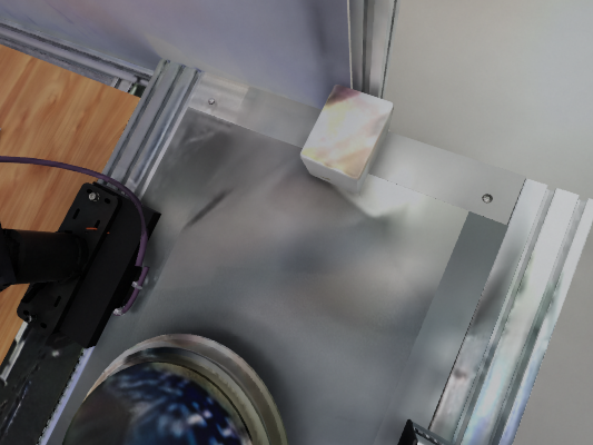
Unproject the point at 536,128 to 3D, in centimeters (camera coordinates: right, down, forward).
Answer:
(100.0, -38.9, 86.8)

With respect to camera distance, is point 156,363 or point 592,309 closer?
point 156,363

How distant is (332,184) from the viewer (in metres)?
0.28

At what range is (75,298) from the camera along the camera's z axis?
13.55 inches

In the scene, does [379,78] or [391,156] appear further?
[391,156]

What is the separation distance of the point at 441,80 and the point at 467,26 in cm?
29.1

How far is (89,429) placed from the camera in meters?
0.26

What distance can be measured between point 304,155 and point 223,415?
255 mm

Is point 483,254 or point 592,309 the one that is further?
point 592,309

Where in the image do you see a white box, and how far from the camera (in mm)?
(343, 155), 226 mm

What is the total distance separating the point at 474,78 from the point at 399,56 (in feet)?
1.14

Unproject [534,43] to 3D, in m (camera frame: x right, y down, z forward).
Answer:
(1.040, -0.776, 0.912)

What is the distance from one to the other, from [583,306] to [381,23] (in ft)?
4.07

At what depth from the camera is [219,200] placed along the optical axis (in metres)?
0.32

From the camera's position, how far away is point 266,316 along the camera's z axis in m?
0.28

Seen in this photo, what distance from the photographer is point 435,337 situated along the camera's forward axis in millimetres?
231

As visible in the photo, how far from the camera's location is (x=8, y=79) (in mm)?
474

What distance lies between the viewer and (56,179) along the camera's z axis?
40.9 centimetres
